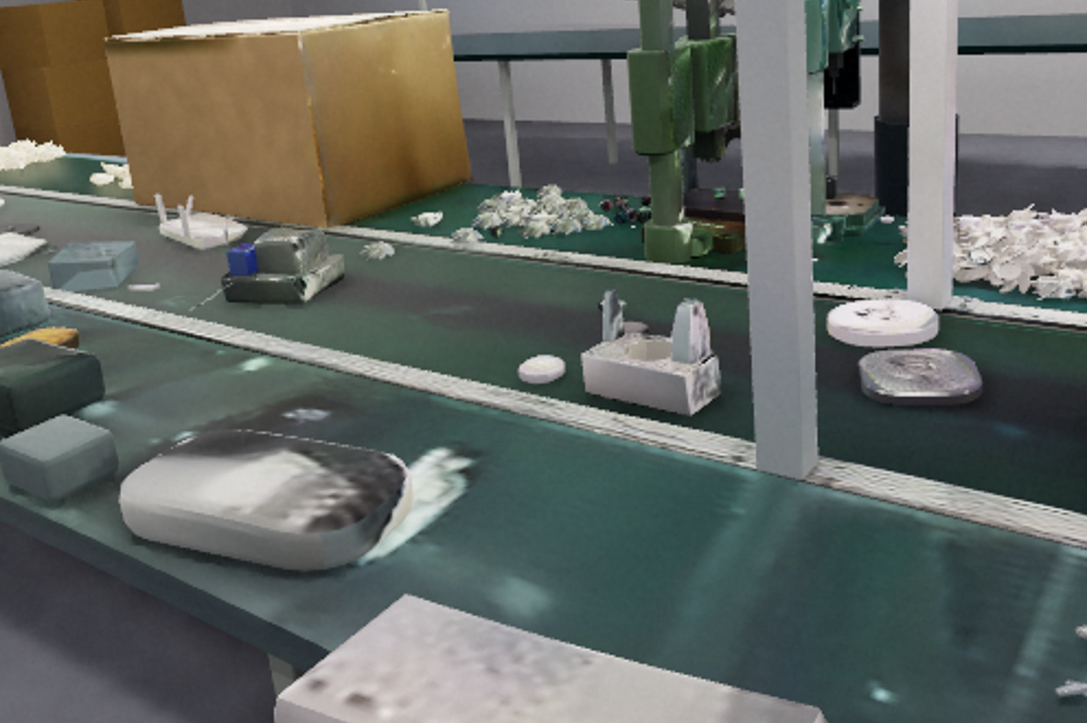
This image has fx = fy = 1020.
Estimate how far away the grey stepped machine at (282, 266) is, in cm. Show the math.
True size ≈ 16.0 cm
Endpoints: (228, 266), (343, 266)
Size in pixels = 343 - 228 = 115 px
Depth = focal length × true size / size in pixels = 1020 × 16.0 / 115 = 141.9 cm
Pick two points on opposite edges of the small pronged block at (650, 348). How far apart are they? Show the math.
True size ≈ 12.5 cm
Endpoints: (603, 338), (718, 364)
Size in pixels = √((718 - 603)² + (364 - 338)²) = 118 px
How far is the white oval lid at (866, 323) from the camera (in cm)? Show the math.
True size ≈ 11.8 cm
Endpoints: (826, 323), (937, 323)
Size in pixels = 937 - 826 = 111 px
Depth = focal length × true size / size in pixels = 1020 × 11.8 / 111 = 108.4 cm
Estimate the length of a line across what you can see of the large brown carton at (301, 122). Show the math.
True size ≈ 68.8 cm
Endpoints: (122, 137), (459, 109)
Size in pixels = √((459 - 122)² + (137 - 109)²) = 338 px
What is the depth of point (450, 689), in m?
0.522
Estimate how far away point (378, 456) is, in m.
0.856
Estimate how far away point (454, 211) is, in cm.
184.0
